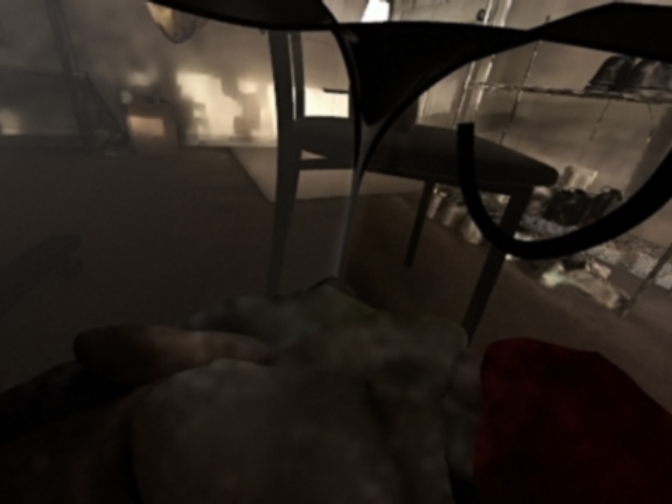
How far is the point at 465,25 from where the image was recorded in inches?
6.93

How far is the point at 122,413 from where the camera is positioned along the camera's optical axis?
115mm

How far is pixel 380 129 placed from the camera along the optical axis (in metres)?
0.305

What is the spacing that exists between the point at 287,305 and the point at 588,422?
10.24 inches

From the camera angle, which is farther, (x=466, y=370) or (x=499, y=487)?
(x=466, y=370)

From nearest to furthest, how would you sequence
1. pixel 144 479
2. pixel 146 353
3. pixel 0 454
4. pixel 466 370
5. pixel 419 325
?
1. pixel 144 479
2. pixel 0 454
3. pixel 146 353
4. pixel 466 370
5. pixel 419 325

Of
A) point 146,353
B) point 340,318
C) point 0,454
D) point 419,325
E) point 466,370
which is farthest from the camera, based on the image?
point 340,318

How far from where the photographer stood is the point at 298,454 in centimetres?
11.4

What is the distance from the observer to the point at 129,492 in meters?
0.092

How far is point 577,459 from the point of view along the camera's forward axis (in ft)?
0.352

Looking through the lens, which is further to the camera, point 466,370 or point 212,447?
point 466,370

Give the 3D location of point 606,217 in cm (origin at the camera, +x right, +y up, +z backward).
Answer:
(16.7, 2.1, -19.0)

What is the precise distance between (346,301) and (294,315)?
67mm

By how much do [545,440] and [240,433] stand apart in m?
0.109

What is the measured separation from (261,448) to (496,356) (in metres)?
0.137

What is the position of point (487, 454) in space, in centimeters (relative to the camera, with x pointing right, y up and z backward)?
(5.5, -7.4, -11.1)

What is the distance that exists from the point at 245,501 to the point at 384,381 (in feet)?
0.298

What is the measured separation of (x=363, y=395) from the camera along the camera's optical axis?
155mm

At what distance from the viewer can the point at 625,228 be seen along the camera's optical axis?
0.184 m

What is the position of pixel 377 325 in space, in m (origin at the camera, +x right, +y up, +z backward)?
(0.033, -0.059, -0.243)

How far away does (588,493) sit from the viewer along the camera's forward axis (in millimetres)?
100

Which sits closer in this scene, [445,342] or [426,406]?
[426,406]

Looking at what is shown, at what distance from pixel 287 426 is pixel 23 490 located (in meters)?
0.089
